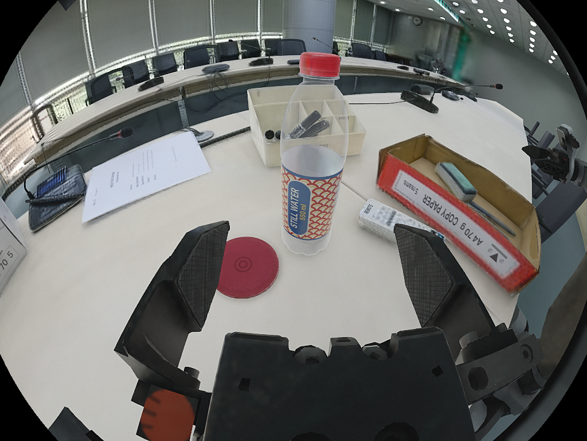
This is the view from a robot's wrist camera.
What's the distance to the clear water bottle at (313, 120) from the camera position? Don't use digits.
sixteen centimetres
How far back from the lens is the white paper sheet at (116, 182)? Don't use digits.
thirty-six centimetres
How wide does the hand have to open to take the clear water bottle at (313, 120)? Don't use digits.
six centimetres
